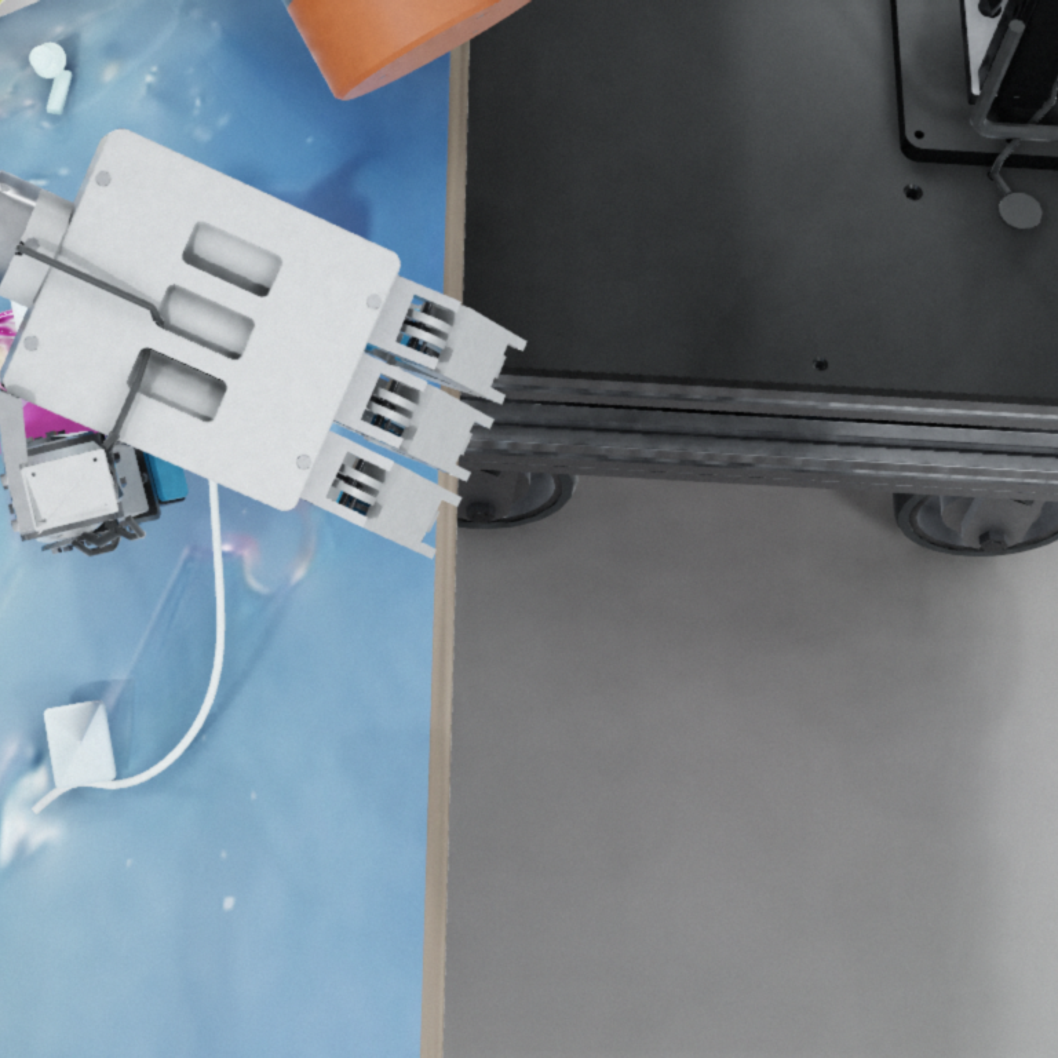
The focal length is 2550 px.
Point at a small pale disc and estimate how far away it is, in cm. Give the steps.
Position in the image: (50, 58)
Endpoints: (43, 44), (64, 105)
Size in pixels = √((64 − 43)² + (105 − 44)²) = 65 px
True size ≈ 3.0 cm
Distance from the camera = focal length × true size / size in pixels = 2550 × 3.0 / 65 = 117.7 cm
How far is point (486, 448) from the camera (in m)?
1.671
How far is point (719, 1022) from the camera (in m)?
1.786
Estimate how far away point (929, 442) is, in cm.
168.4
